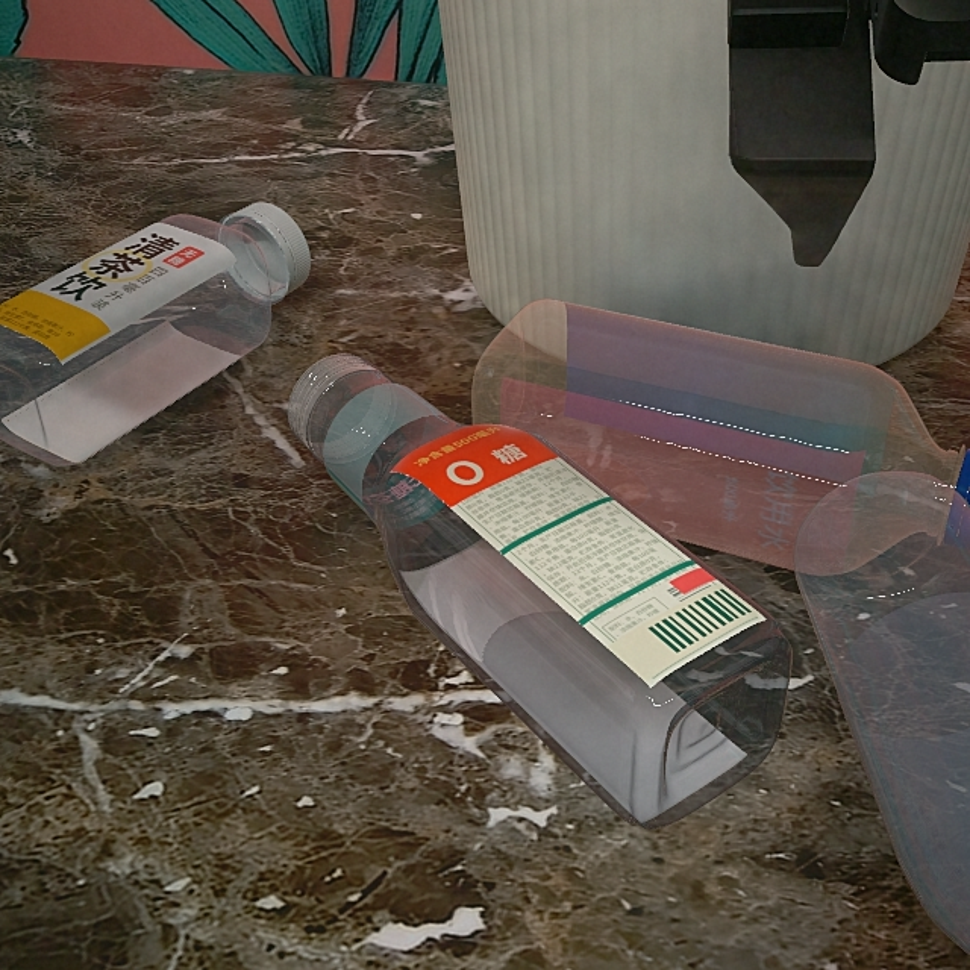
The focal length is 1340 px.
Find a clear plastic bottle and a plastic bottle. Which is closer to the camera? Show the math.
Clear plastic bottle: pixel (620, 705), depth ≈ 33.7 cm
Plastic bottle: pixel (73, 325), depth ≈ 48.7 cm
Depths: 33.7 < 48.7
Closer: clear plastic bottle
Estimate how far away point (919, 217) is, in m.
0.500
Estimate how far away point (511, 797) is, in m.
0.377
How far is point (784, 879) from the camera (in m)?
0.353
